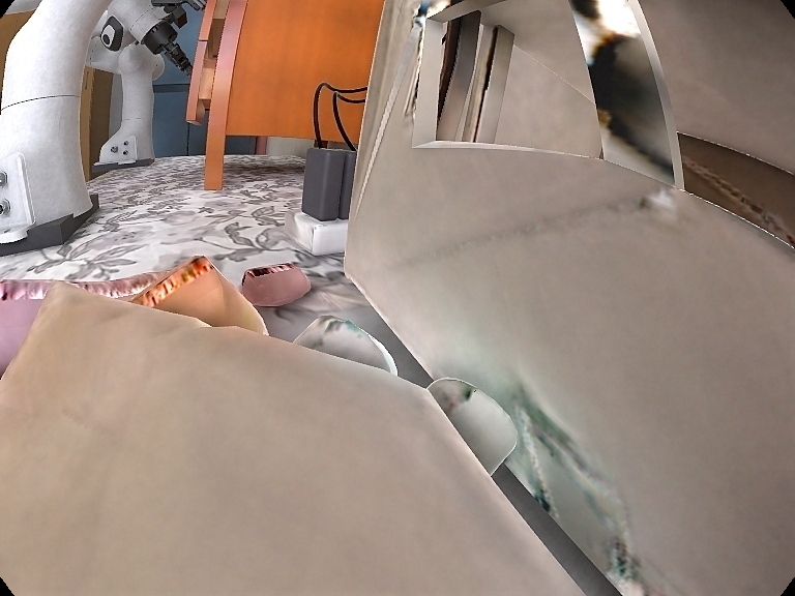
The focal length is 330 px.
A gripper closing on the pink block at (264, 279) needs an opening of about 0.024 metres.
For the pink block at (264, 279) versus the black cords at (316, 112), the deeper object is the black cords.
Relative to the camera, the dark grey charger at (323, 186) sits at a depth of 0.259 metres.
